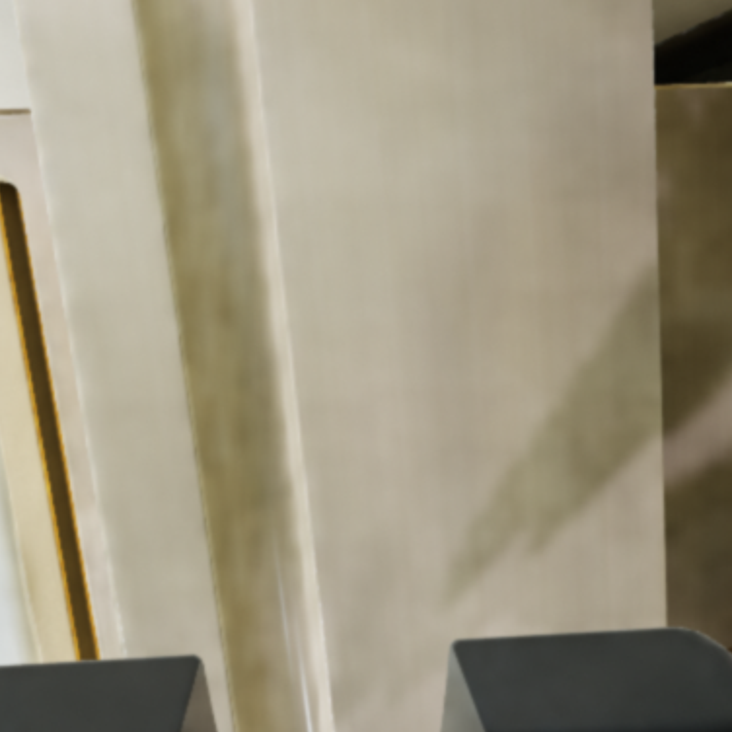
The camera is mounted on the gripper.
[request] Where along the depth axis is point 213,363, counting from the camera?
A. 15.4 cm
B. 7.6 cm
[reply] A. 15.4 cm
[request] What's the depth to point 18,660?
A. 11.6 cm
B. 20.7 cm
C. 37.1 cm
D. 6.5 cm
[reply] C. 37.1 cm
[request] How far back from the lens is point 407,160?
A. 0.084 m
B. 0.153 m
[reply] B. 0.153 m
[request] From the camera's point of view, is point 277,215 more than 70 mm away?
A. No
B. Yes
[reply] B. Yes
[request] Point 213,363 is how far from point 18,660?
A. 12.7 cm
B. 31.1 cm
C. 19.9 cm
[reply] B. 31.1 cm
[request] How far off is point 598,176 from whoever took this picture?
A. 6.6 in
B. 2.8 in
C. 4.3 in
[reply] A. 6.6 in
